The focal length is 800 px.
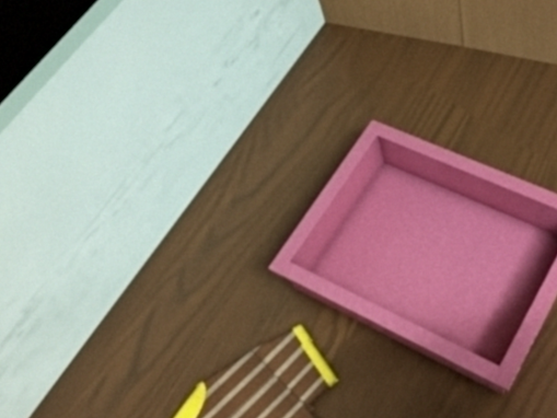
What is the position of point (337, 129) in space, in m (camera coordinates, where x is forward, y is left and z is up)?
(1.328, -0.098, 0.131)

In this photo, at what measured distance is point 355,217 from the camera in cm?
122.8

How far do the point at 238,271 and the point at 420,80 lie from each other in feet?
1.460

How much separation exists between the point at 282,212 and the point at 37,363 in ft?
1.331

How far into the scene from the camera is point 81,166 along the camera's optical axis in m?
1.086

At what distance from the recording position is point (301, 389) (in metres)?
1.109

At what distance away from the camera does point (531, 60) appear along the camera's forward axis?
1.307m

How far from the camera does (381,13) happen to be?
54.05 inches

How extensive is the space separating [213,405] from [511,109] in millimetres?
645

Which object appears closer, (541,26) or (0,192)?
(0,192)

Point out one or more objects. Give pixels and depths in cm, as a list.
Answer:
- tub (396, 220): 120.8 cm

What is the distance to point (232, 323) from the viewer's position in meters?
1.192

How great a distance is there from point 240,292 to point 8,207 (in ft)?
1.169

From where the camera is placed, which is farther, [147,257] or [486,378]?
[147,257]

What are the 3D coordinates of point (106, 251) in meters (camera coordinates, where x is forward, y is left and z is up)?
(1.196, 0.242, -0.059)

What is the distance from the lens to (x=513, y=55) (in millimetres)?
1318

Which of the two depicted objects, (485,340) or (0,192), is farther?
(485,340)

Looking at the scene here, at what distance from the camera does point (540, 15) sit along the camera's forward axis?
121.1cm
